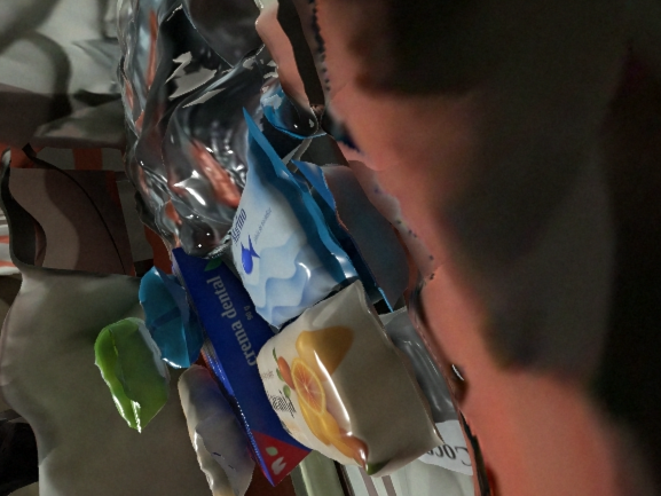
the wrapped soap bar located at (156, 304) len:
60 millimeters
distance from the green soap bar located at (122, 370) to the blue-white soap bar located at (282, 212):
138 millimeters
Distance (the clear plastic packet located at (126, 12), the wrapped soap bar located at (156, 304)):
186 millimeters
